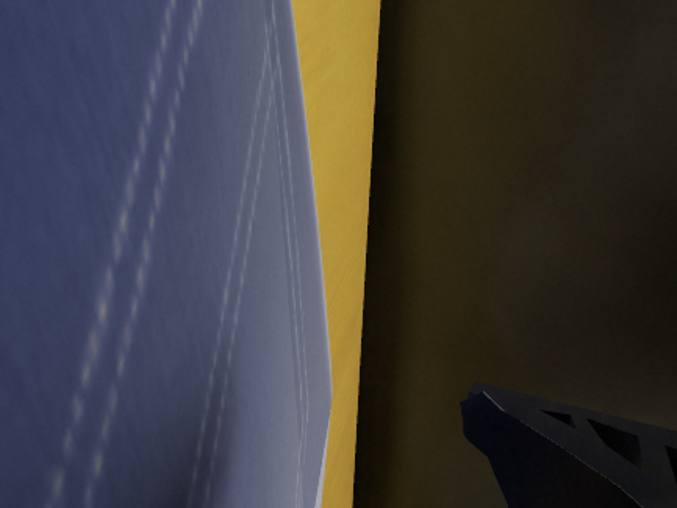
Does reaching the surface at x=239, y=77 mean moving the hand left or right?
To line up with the surface at x=239, y=77, the gripper must shift right.
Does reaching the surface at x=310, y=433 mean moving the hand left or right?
To line up with the surface at x=310, y=433, the gripper must shift right.
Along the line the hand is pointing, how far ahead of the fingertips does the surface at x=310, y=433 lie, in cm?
The remaining forward travel before the fingers are even with the surface at x=310, y=433 is 9.8 cm.
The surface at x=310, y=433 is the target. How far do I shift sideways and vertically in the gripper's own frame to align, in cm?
In the end effector's frame, pointing the fingers straight at the surface at x=310, y=433 calls for a shift of 3.5 cm right and 5.6 cm down.
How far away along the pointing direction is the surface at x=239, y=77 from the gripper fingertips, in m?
The approach depth from the fingertips to the surface at x=239, y=77 is about 0.025 m.
